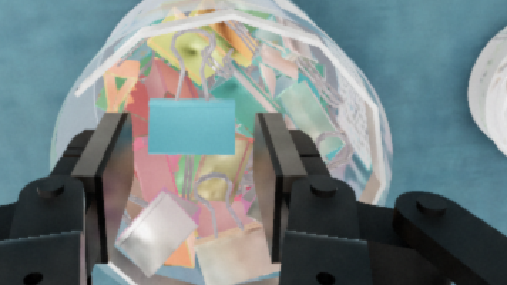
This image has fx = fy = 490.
From the fingertips, how far forward (along the gripper axis) is the binder clip at [210, 124]? Give it in cm. Return JSON.
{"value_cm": 0.9}
gripper has to go left to reach the surface at [245, 54]? Return JSON.
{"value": false}
the move, not forward, that aims the claw at the binder clip at [210, 124]? Give it in cm. Return JSON. Positive means left and down.
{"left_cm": -0.5, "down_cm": -0.4}
Suppose you drive the end effector forward by 5.9 centimeters. Would you still come up short of the surface at [245, 54]? Return JSON.
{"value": false}
Range to the surface at [197, 220]? Give it in cm. Return JSON.
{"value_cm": 15.0}
What planar move lines the claw up with the surface at [130, 104], no forward motion? Give it in cm. Return JSON. Positive means left and down.
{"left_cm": 2.0, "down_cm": -0.5}
Gripper needs to face the surface at [197, 220]. What's the shift across and up/down? Give it in cm. Return JSON. Count left and down as positive.
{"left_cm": -0.1, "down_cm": 2.7}
